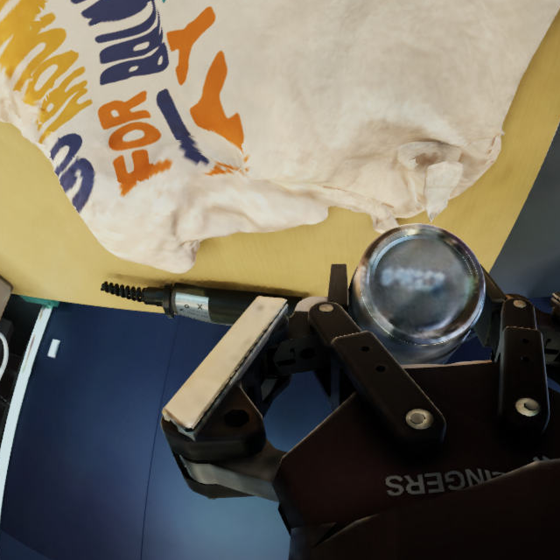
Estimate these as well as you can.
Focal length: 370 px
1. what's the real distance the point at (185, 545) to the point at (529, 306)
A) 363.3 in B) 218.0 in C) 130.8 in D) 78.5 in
D
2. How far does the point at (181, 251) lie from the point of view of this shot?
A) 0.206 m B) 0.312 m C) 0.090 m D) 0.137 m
B
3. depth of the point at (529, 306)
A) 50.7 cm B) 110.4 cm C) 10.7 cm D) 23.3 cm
C
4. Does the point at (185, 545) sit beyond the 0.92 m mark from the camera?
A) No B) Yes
B
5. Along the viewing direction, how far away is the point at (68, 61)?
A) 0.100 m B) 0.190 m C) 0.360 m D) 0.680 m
B
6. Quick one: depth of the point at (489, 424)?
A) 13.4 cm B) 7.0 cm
B
